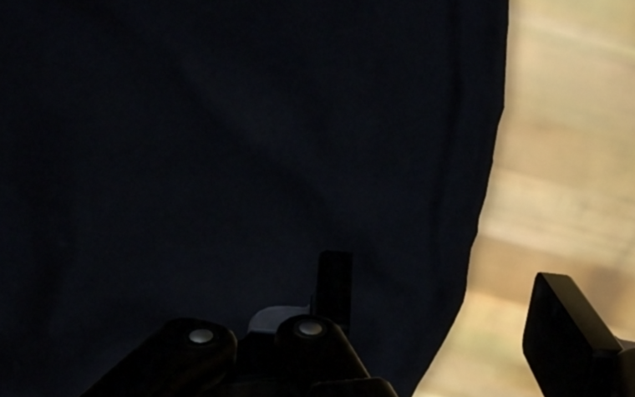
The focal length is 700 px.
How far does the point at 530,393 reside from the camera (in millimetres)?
306

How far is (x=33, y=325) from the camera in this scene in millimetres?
293

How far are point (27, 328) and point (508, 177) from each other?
20.8 cm

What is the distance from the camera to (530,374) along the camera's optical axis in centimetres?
30.3

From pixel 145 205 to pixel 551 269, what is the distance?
0.166 meters

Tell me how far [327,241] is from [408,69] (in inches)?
2.88

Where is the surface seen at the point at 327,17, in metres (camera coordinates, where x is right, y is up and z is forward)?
(0.003, 0.063, 0.251)

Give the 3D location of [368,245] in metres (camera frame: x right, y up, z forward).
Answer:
(0.020, -0.019, 0.278)

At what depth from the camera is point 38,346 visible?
296mm

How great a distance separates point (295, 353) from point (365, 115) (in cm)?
16.0

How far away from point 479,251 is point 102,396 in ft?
0.694

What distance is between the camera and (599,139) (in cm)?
27.0

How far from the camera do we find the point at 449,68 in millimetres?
254

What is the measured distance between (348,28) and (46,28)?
0.109 meters

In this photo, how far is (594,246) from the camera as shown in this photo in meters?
0.283

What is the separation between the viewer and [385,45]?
253 mm

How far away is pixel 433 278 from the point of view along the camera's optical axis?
282mm

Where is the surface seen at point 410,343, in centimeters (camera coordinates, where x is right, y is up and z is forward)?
(3.9, -6.0, 29.0)
